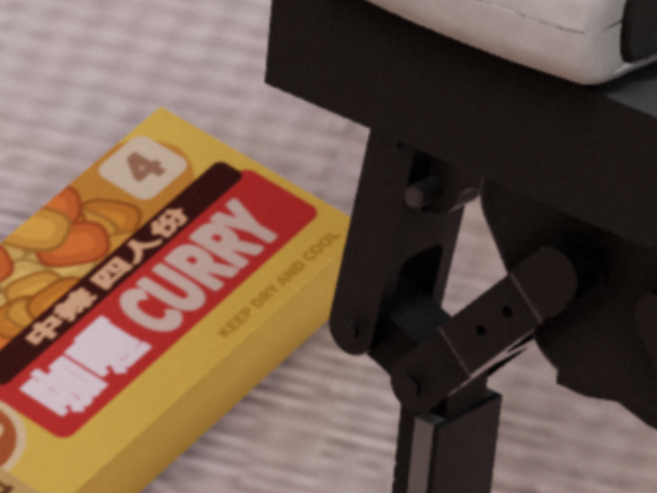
Question: Of the spot at pixel (562, 206) and the spot at pixel (297, 318), which is a longer way from the camera? Use a full sentence.
Answer: Of the spot at pixel (562, 206) and the spot at pixel (297, 318), the more remote from the camera is the spot at pixel (297, 318).

Question: Pick the farther one: the spot at pixel (432, 145) or the yellow food box at (184, 268). Use a full sentence.
Answer: When the spot at pixel (432, 145) and the yellow food box at (184, 268) are compared by camera distance, the farther is the yellow food box at (184, 268).

Question: What's the depth to the spot at pixel (528, 299)? Use a full sentence.
Answer: The spot at pixel (528, 299) has a depth from the camera of 0.810m.

Question: need distance the yellow food box at (184, 268) to the spot at pixel (528, 299)
Use a full sentence.
Answer: The straight-line distance between the yellow food box at (184, 268) and the spot at pixel (528, 299) is 0.185m.

